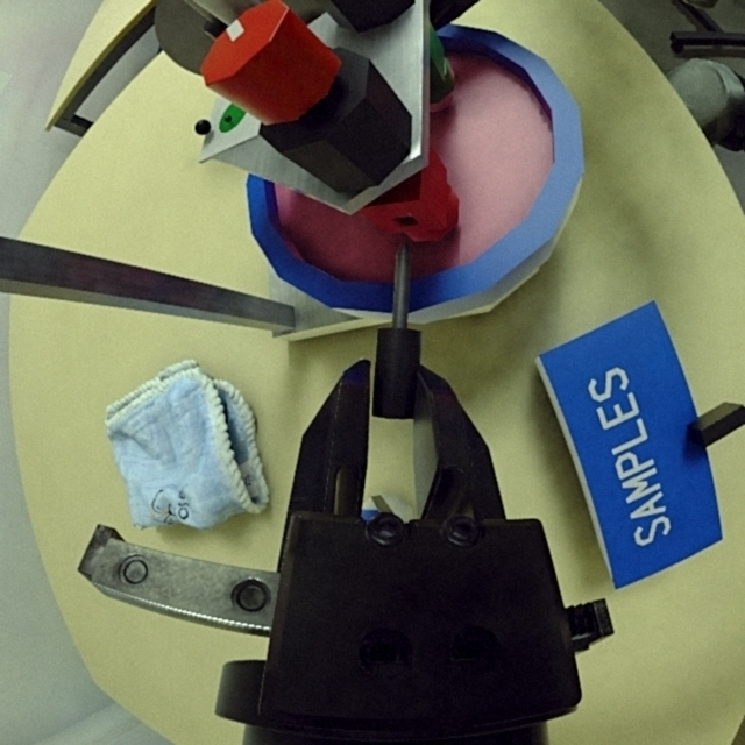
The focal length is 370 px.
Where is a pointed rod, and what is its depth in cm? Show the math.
Location: (395, 377)
Edges: (393, 418), (405, 243)
Size in the image = √((405 − 393)² + (418 − 243)²) = 175 px
Real size ≈ 5.6 cm
Distance = focal length × real size / size in the image = 370 × 5.6 / 175 = 11.8 cm
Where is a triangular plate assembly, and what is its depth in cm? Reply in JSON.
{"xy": [271, 76], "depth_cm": 5.0}
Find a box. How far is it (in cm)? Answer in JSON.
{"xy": [654, 437], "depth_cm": 12.3}
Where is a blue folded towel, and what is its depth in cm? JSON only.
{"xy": [193, 454], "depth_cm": 24.2}
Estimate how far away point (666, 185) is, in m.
0.156
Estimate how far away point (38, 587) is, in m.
0.728
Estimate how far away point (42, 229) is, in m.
0.523
